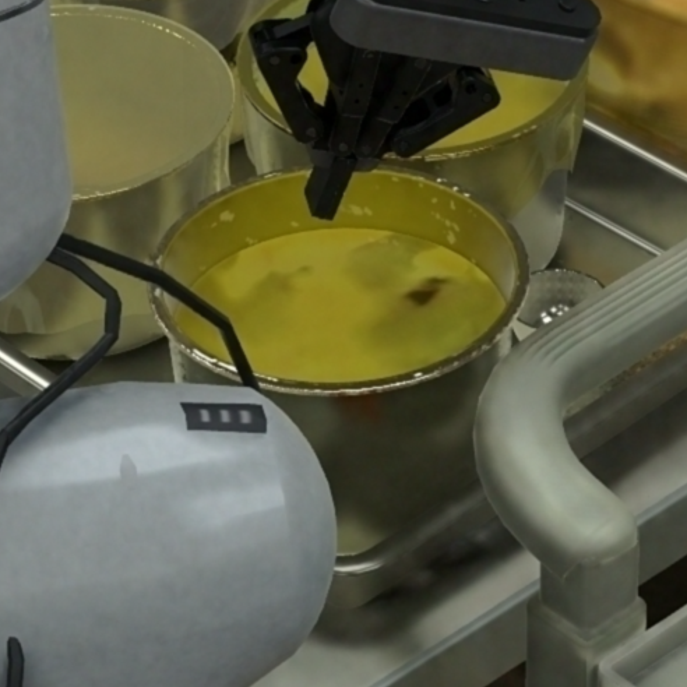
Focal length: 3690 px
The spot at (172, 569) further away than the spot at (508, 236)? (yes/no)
No.
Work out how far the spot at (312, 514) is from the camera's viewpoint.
~1.23 m.
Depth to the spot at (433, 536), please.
~1.91 m.
